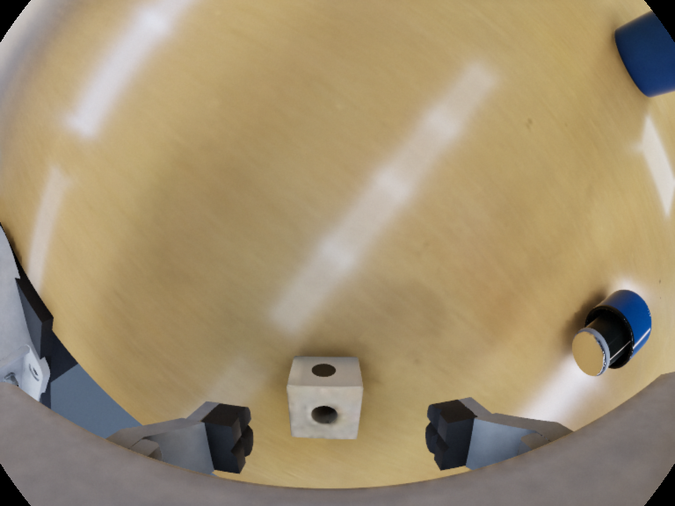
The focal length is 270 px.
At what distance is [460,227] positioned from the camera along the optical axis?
0.113 m

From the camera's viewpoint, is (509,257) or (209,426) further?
(509,257)

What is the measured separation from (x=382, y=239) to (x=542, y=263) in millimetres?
90

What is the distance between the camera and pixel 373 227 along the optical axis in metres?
0.112

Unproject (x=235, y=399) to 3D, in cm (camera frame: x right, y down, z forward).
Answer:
(-5.5, 7.8, 12.5)

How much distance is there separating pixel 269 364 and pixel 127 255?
0.093 m

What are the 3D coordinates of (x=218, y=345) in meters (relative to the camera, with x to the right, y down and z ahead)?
(-0.058, 0.045, 0.120)

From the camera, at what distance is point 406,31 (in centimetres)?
9.8

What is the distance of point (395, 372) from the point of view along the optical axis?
12.3 cm

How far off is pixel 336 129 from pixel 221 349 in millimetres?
114

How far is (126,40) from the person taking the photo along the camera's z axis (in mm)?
93

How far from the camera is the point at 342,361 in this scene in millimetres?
117

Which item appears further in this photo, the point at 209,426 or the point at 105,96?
the point at 105,96

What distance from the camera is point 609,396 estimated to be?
138 millimetres

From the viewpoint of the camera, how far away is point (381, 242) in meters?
0.113

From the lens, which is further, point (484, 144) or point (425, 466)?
point (425, 466)

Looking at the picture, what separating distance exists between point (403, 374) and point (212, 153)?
13.7cm
